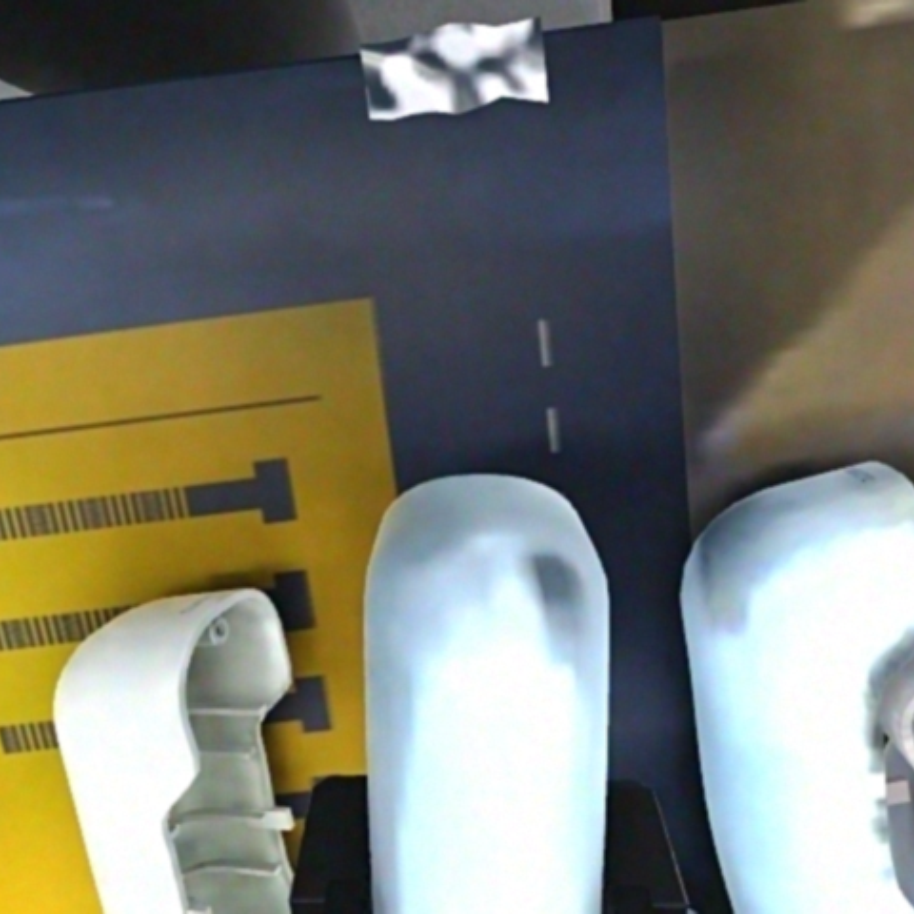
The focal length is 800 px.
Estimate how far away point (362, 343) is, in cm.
14.4
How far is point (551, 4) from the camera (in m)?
0.57
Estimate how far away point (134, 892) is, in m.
0.13
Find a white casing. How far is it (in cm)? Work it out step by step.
Location: (450, 705)
Edges: (366, 694), (606, 694)
Size in pixels = 606 - 366 = 240 px
Actual size: about 2.7 cm
Distance from the camera = focal length * actual size / size in pixels = 800 * 2.7 / 240 = 9.0 cm
